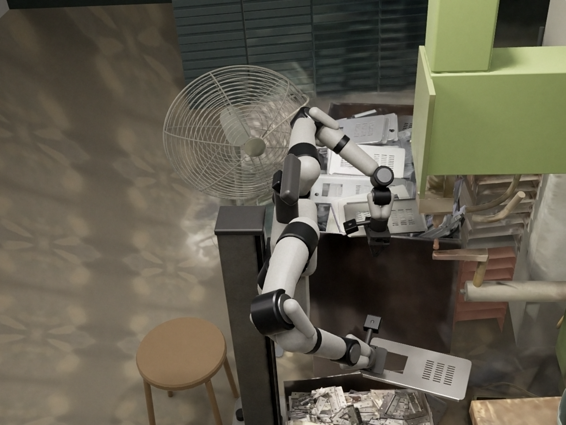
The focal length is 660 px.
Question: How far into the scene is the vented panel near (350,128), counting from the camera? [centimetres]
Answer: The depth is 266 cm.

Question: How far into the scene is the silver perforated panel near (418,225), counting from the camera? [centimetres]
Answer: The depth is 228 cm.

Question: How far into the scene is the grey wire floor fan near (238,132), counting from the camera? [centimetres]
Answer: The depth is 289 cm.

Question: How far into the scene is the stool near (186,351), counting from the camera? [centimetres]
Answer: The depth is 240 cm.

